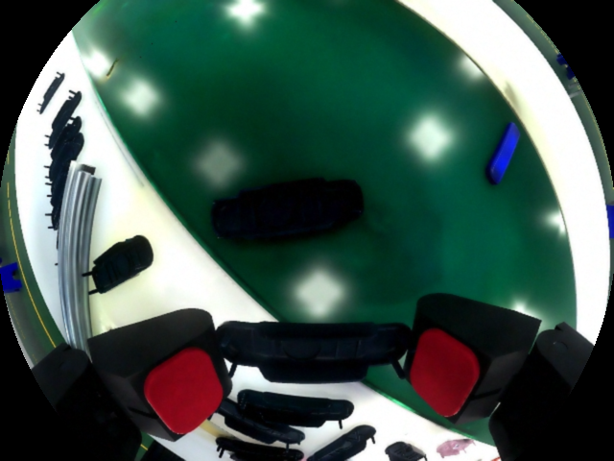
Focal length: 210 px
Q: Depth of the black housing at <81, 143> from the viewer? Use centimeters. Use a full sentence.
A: In camera coordinates, the black housing at <81, 143> has a depth of 11.2 cm.
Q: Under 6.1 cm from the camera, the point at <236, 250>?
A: no
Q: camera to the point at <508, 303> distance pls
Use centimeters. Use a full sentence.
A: The z-distance from the camera to the point at <508, 303> is 13.0 cm.
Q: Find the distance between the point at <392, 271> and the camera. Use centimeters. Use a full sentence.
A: The estimated depth of the point at <392, 271> from the camera is 12.8 cm.
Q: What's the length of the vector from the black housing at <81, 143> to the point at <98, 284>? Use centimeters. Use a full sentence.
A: Measured in 3D, the distance from the black housing at <81, 143> to the point at <98, 284> is 14.0 cm.
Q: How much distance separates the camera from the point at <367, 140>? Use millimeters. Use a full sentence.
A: The distance from the camera to the point at <367, 140> is 124 mm.
